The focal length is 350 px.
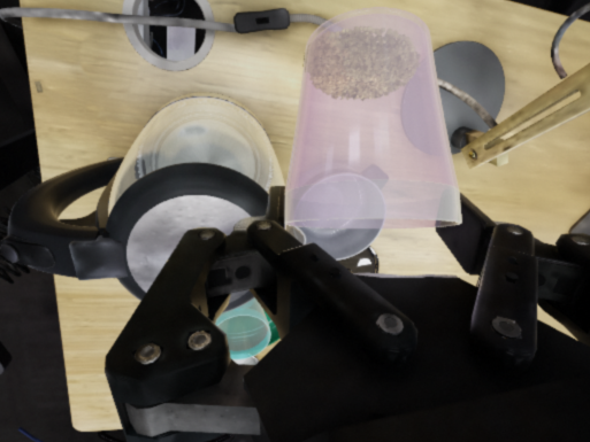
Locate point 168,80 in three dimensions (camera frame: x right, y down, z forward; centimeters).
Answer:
(-14.4, -15.9, 38.9)

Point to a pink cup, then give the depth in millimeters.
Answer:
[349,168], 121 millimeters

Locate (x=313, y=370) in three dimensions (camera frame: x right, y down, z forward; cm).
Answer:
(0.4, 3.0, 7.2)

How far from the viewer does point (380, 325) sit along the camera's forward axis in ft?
0.237

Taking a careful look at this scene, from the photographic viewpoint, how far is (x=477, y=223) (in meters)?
0.131

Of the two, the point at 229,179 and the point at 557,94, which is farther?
the point at 557,94

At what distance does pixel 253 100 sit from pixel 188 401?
391 mm

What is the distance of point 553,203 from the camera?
583 mm

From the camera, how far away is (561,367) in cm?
7.2

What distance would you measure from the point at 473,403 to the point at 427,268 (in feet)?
1.932

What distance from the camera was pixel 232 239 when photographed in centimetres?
12.1

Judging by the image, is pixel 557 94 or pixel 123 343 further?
pixel 557 94

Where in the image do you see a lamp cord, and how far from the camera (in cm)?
(266, 21), 36.6 cm

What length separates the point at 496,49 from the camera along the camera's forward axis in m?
0.446

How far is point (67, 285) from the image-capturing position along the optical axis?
479 millimetres

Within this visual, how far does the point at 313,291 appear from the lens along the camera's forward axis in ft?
0.282

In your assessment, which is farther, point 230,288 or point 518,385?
point 230,288

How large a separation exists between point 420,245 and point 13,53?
117.3 cm

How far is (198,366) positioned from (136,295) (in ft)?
0.645
